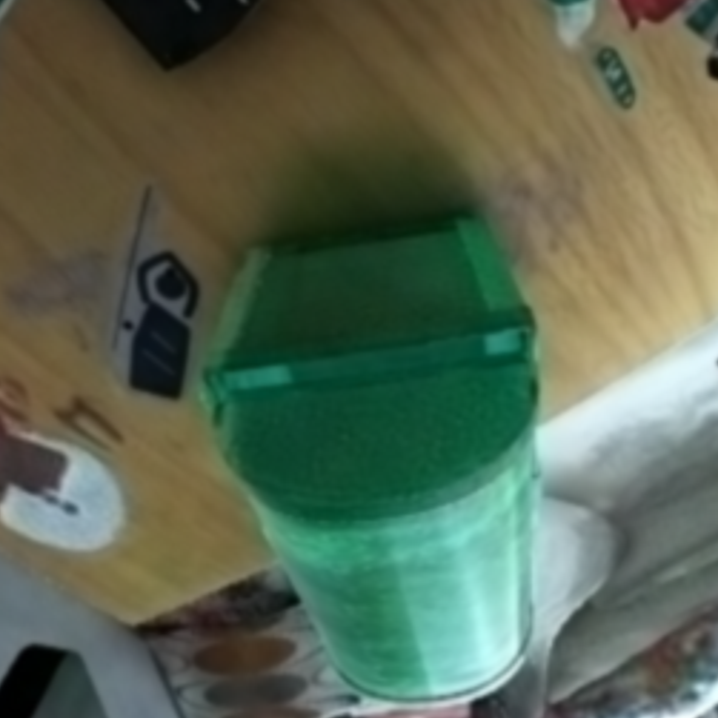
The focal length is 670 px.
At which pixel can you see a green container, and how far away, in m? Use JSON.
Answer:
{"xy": [404, 573], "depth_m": 0.152}

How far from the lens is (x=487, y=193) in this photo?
0.20 m

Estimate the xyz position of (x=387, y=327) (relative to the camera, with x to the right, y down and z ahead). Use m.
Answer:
(0.007, -0.008, 0.160)

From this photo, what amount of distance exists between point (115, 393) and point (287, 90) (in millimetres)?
138

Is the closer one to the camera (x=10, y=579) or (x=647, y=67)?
(x=647, y=67)

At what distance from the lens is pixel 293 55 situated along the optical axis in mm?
169

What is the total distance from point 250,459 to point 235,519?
0.546 feet

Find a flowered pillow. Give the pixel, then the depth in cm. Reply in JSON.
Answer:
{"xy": [593, 716], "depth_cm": 100.1}

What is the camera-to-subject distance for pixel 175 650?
1197mm

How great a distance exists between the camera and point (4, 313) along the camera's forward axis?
22.4 cm

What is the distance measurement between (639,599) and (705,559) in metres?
0.14

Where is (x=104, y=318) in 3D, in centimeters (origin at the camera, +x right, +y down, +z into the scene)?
(-9.1, -1.3, 22.6)

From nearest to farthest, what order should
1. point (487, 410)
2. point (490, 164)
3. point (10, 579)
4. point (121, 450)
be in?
1. point (487, 410)
2. point (490, 164)
3. point (121, 450)
4. point (10, 579)

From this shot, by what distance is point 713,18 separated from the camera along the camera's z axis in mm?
158

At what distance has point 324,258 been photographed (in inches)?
7.73

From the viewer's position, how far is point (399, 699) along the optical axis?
0.681 feet

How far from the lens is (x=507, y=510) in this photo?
0.15 metres

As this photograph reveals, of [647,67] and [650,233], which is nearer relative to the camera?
[647,67]

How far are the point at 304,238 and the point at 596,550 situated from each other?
104.0 centimetres
